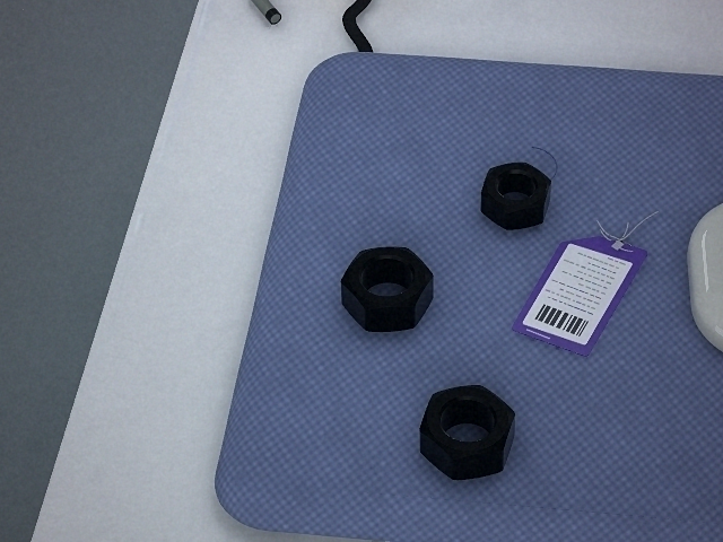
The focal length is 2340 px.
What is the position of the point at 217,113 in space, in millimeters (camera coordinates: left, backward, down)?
(107, -1747, -118)

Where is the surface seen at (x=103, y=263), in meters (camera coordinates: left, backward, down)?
(0.287, -2.607, -0.008)

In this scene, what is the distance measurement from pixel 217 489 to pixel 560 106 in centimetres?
40.9

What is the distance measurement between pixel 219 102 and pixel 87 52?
1.111 m

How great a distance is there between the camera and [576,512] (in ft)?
4.808

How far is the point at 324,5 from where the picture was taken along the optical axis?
1824 millimetres

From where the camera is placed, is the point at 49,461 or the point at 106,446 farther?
the point at 49,461

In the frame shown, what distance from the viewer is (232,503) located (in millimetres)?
1484

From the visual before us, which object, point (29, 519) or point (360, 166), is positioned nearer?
point (360, 166)

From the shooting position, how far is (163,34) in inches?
112.33

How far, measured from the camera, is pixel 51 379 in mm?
2498

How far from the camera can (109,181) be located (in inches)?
105.94

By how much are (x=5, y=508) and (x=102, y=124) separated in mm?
555

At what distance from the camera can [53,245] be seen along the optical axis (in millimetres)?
2626

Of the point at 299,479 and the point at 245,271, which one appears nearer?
the point at 299,479

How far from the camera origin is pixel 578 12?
5.948ft

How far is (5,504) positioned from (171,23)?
733 mm
